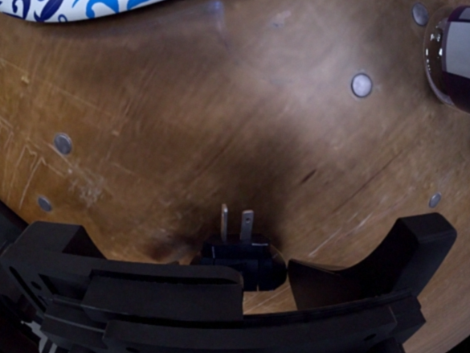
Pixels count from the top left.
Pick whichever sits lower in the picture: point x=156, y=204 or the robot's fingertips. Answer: the robot's fingertips
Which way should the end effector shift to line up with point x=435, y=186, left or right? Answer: right
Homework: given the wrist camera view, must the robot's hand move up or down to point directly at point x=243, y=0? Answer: up
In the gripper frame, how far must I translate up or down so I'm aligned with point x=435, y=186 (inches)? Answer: 2.2 up
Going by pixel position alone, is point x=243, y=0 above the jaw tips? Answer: yes
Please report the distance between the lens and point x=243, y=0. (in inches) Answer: 3.7
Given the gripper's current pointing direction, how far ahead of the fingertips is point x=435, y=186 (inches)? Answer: 0.4
